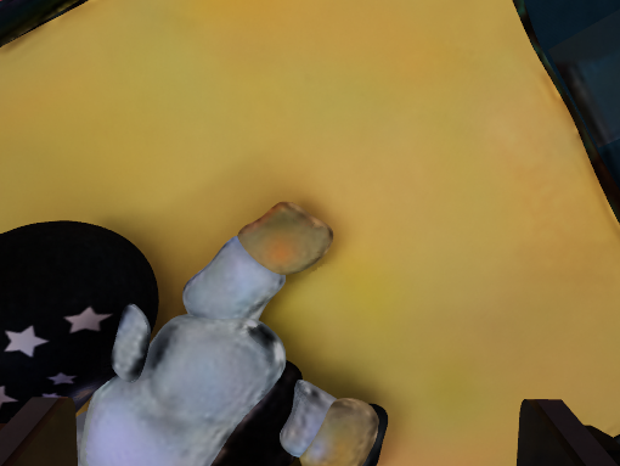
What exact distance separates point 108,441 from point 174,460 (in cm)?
2.6

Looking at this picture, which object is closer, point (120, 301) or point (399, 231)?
point (120, 301)

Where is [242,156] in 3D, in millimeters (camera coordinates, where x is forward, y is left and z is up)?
(330, 30, 34)

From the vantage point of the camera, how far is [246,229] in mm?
312

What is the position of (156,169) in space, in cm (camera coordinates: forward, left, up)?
(33.2, 6.8, 2.8)

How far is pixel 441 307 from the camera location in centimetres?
34.0

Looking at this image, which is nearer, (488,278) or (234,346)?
(234,346)

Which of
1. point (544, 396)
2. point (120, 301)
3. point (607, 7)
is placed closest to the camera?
point (120, 301)

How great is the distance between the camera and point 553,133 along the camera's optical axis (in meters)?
0.33

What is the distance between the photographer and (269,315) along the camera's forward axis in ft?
1.12

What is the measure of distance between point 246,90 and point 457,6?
0.324 ft

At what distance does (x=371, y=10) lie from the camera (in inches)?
12.57

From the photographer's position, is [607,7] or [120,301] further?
[607,7]

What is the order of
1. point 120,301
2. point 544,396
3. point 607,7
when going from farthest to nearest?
point 544,396 > point 607,7 > point 120,301

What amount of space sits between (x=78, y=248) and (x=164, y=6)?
114 millimetres

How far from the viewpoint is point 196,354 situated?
292 mm

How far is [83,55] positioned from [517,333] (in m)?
0.23

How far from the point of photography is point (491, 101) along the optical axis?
325 mm

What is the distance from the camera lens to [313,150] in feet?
1.08

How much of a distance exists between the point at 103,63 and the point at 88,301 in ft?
0.37

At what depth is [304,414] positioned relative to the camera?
0.31 metres

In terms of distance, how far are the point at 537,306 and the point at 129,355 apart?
182 mm

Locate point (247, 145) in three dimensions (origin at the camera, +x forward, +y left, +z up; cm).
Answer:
(33.0, 2.8, 3.9)
